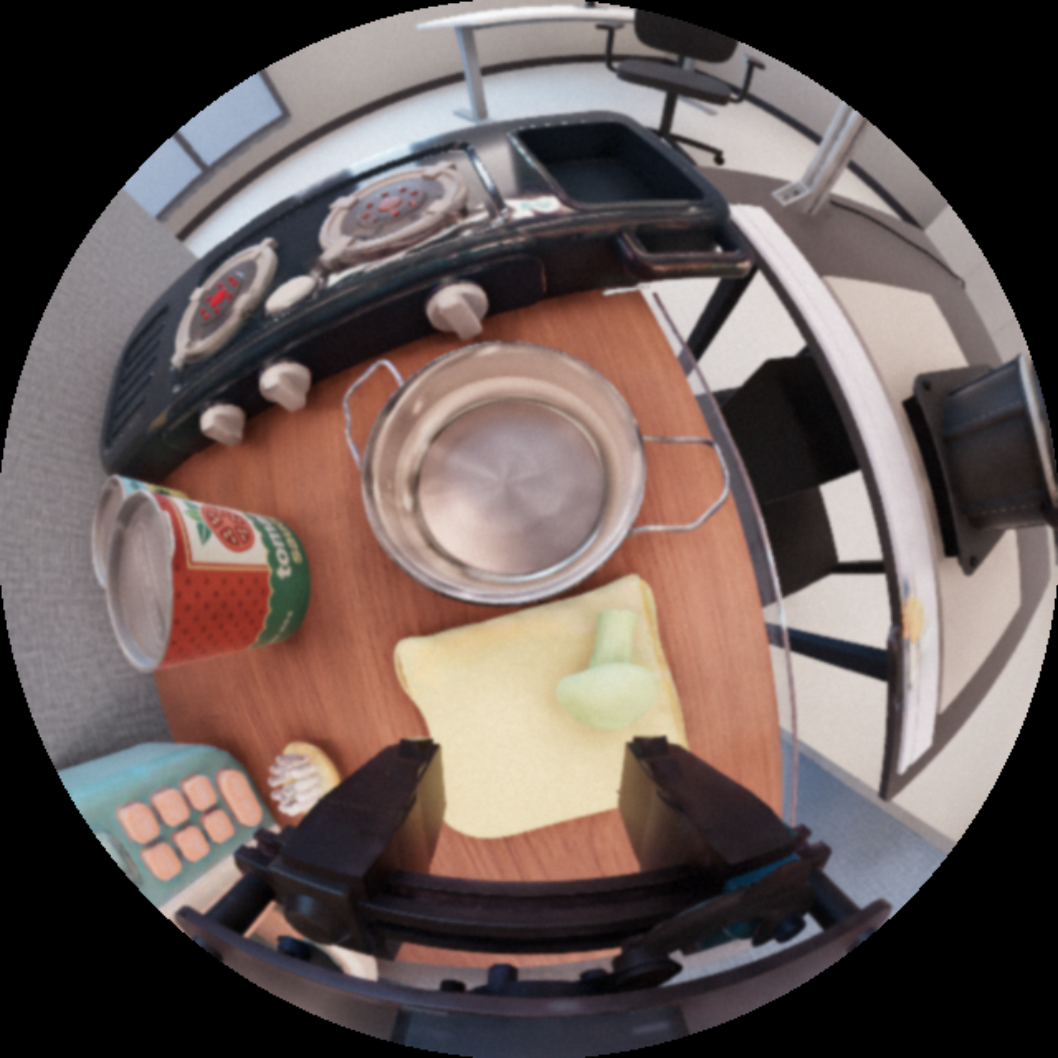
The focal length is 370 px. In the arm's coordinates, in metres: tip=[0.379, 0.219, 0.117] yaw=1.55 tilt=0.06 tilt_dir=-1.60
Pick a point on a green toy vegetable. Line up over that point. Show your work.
Green toy vegetable: at (605, 681)
Where the gripper would land: (540, 706)
Error right in the picture ≈ 0.020 m
Error up in the picture ≈ 0.019 m
Picture right, in the arm's axes = (cos(yaw), sin(yaw)) = (cos(1.55), sin(1.55)) = (0.021, 1.000)
Picture up, in the arm's axes = (-sin(yaw), cos(yaw)) = (-1.000, 0.021)
Move = error right × picture right + error up × picture up = 0.020 × (0.021, 1.000) + 0.019 × (-1.000, 0.021) = (-0.019, 0.020) m
Target = tip + move = (0.379, 0.219) + (-0.019, 0.020) = (0.360, 0.239) m
Distance to move = √((-0.019)² + 0.020²) = 0.028 m
Lined up to begin with (within 0.02 m)? 0.028 ≥ 0.02, so no
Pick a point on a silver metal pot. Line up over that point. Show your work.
Silver metal pot: at (505, 481)
Where the gripper would land: (540, 706)
Error right in the picture ≈ -0.015 m
Error up in the picture ≈ 0.089 m
Picture right, in the arm's axes = (cos(yaw), sin(yaw)) = (cos(1.55), sin(1.55)) = (0.021, 1.000)
Picture up, in the arm's axes = (-sin(yaw), cos(yaw)) = (-1.000, 0.021)
Move = error right × picture right + error up × picture up = -0.015 × (0.021, 1.000) + 0.089 × (-1.000, 0.021) = (-0.089, -0.013) m
Target = tip + move = (0.379, 0.219) + (-0.089, -0.013) = (0.290, 0.206) m
Distance to move = √((-0.089)² + (-0.013)²) = 0.090 m
Lined up to begin with (within 0.02 m)? 0.090 ≥ 0.02, so no
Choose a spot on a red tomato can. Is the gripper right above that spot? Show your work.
Red tomato can: at (202, 554)
Where the gripper would land: (540, 706)
Error right in the picture ≈ -0.111 m
Error up in the picture ≈ 0.055 m
Picture right, in the arm's axes = (cos(yaw), sin(yaw)) = (cos(1.55), sin(1.55)) = (0.021, 1.000)
Picture up, in the arm's axes = (-sin(yaw), cos(yaw)) = (-1.000, 0.021)
Move = error right × picture right + error up × picture up = -0.111 × (0.021, 1.000) + 0.055 × (-1.000, 0.021) = (-0.057, -0.110) m
Target = tip + move = (0.379, 0.219) + (-0.057, -0.110) = (0.322, 0.109) m
Distance to move = √((-0.057)² + (-0.110)²) = 0.124 m
Lined up (within 0.02 m)? 0.124 ≥ 0.02, so no
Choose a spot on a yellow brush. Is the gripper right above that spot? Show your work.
Yellow brush: at (303, 787)
Where the gripper would land: (540, 706)
Error right in the picture ≈ -0.099 m
Error up in the picture ≈ -0.044 m
Picture right, in the arm's axes = (cos(yaw), sin(yaw)) = (cos(1.55), sin(1.55)) = (0.021, 1.000)
Picture up, in the arm's axes = (-sin(yaw), cos(yaw)) = (-1.000, 0.021)
Move = error right × picture right + error up × picture up = -0.099 × (0.021, 1.000) + (-0.044) × (-1.000, 0.021) = (0.042, -0.100) m
Target = tip + move = (0.379, 0.219) + (0.042, -0.100) = (0.421, 0.119) m
Distance to move = √(0.042² + (-0.100)²) = 0.108 m
Lined up (within 0.02 m)? 0.108 ≥ 0.02, so no
